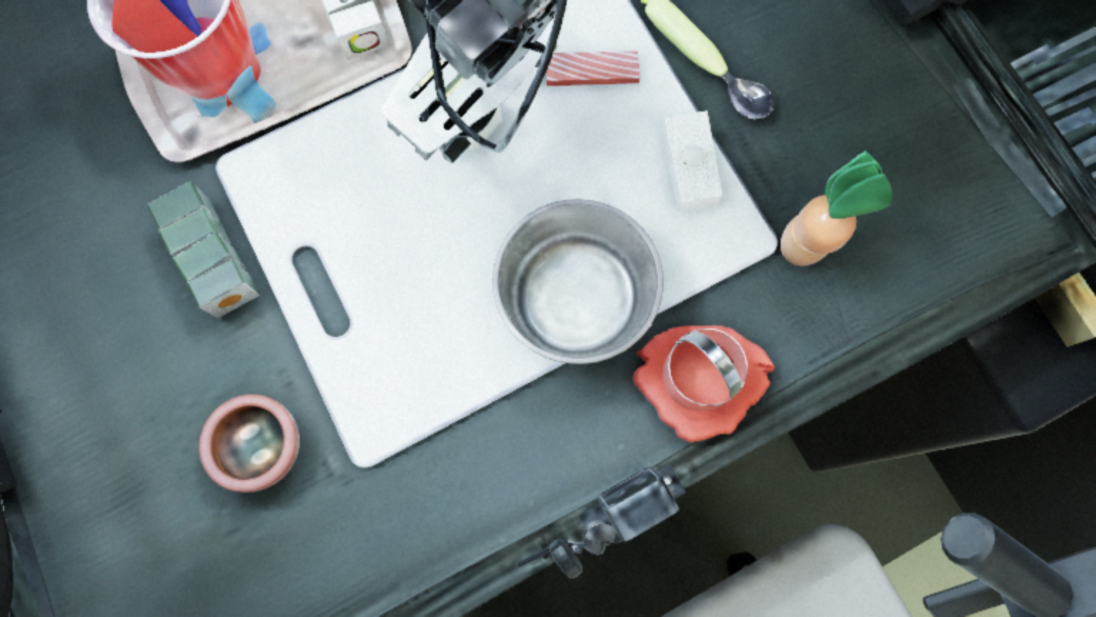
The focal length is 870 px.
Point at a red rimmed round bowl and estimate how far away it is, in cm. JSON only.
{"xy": [229, 449], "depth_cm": 63.9}
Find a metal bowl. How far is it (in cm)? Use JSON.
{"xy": [570, 262], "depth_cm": 67.4}
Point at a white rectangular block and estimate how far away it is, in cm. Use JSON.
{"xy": [691, 162], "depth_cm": 66.9}
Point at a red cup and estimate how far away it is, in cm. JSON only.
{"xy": [231, 73], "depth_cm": 66.6}
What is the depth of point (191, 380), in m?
0.66
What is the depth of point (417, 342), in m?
0.66
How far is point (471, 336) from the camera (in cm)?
66.2
